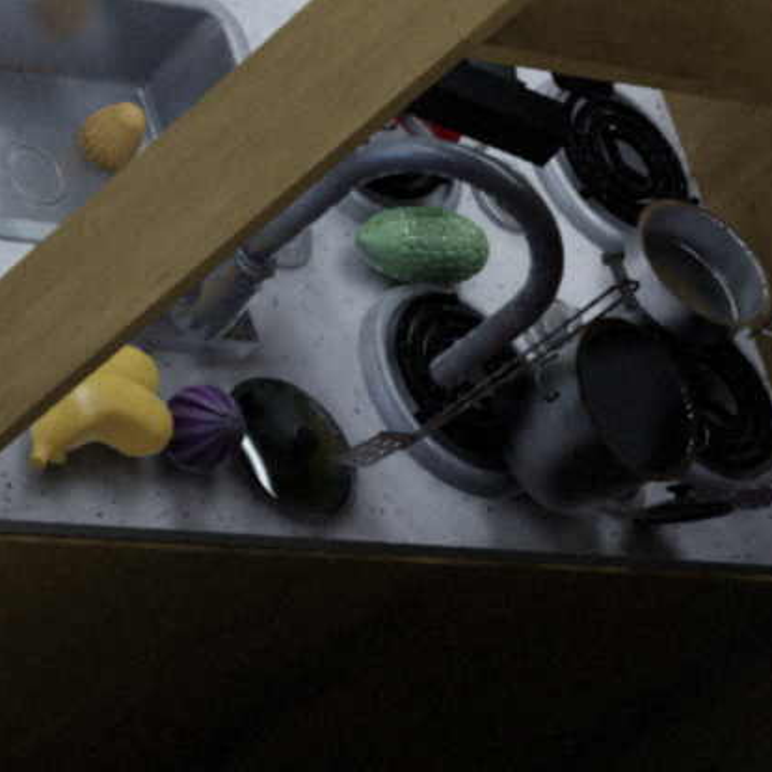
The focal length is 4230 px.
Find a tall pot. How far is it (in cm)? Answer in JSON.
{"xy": [566, 439], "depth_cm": 225.9}
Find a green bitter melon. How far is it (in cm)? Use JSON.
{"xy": [410, 233], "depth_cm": 231.5}
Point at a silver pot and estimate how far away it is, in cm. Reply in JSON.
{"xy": [681, 250], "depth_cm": 250.0}
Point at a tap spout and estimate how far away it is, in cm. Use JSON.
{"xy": [428, 153], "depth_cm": 209.4}
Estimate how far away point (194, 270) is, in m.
1.873
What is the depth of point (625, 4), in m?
1.846
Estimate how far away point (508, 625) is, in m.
2.373
